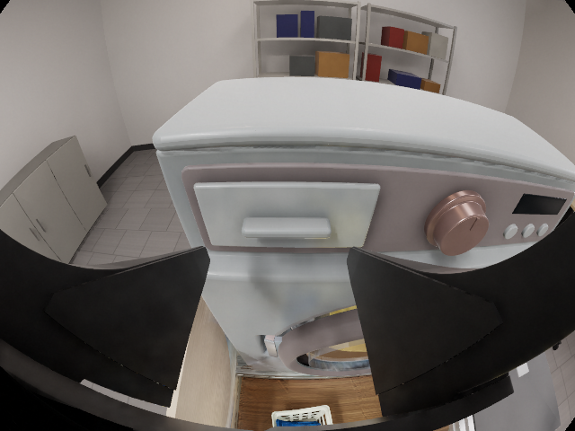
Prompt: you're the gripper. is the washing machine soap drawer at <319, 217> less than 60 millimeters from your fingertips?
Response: Yep

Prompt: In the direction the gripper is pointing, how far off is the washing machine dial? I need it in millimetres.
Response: Around 11 millimeters

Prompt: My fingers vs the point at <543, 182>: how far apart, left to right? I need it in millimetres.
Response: 212 millimeters right

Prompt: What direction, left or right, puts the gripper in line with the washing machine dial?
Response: Right

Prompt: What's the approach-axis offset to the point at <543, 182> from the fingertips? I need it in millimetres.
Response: Around 27 millimeters

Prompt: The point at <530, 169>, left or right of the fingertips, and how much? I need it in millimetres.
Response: 178 millimeters right

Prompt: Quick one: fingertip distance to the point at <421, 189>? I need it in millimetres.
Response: Around 90 millimeters

